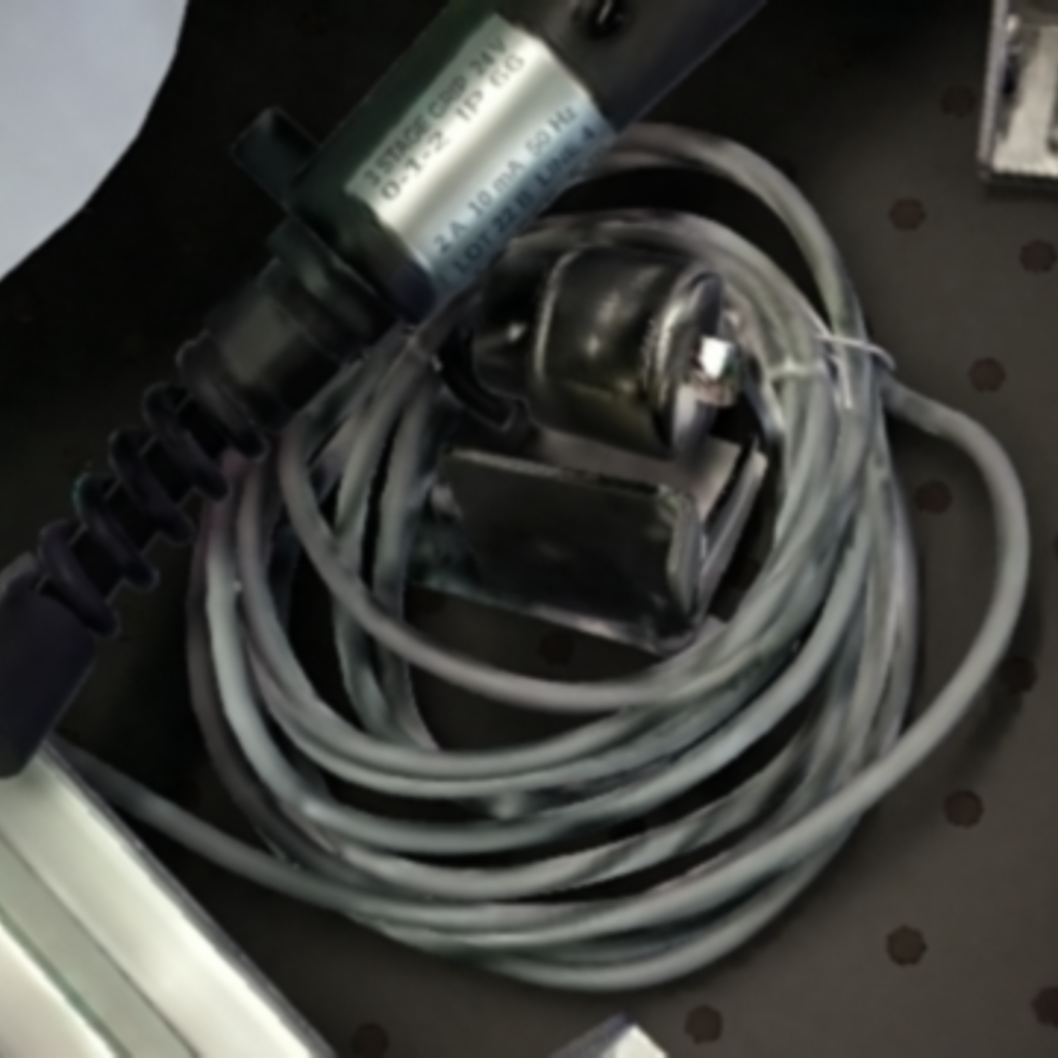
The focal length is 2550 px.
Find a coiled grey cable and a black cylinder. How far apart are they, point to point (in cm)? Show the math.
Coiled grey cable: pixel (827, 465), depth: about 42.7 cm
Black cylinder: pixel (383, 221), depth: about 42.6 cm
Offset across the image: about 8.5 cm
Depth offset = 42.7 - 42.6 = 0.1 cm
Total distance = sqrt(offset across the image^2 + depth offset^2) = sqrt(8.5^2 + 0.1^2) = 8.5 cm
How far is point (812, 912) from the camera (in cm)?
42.7
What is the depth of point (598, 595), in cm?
43.8
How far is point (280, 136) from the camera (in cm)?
44.8
